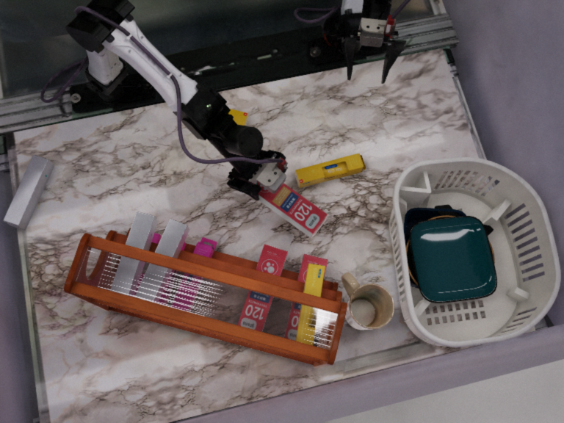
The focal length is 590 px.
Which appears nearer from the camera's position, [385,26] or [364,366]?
[385,26]

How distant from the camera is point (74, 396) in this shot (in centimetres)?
128.3

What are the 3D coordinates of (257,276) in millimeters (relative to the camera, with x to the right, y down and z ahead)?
(-50, 132, 1205)

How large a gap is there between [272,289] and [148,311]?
0.730 ft

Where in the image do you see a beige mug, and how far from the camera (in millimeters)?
[362, 305], 1350 millimeters

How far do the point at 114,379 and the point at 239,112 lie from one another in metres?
0.676

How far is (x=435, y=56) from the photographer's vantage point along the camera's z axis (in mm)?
1539

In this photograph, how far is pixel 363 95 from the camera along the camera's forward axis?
4.927 ft

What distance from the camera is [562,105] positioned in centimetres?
117.1

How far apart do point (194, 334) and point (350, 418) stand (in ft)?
2.999

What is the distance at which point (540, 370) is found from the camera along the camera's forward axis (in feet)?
6.821

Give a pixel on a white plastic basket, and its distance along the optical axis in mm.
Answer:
[516, 293], 1328 mm

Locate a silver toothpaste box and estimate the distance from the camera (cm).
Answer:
(21, 204), 134.9 cm

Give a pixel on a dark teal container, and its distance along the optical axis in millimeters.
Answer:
(462, 272), 1311 millimeters

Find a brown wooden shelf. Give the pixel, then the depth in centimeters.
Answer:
(243,305), 105.8 centimeters

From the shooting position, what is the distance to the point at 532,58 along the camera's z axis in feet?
4.078

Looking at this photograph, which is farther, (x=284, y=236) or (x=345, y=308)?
(x=284, y=236)

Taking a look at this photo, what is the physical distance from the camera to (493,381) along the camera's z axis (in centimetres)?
206.3

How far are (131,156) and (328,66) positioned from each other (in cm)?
54.5

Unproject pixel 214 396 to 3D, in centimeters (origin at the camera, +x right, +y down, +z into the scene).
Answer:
(-14.8, 40.3, 129.3)

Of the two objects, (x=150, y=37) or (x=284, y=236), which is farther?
(x=150, y=37)

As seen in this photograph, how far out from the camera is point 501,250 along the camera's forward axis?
4.598 feet
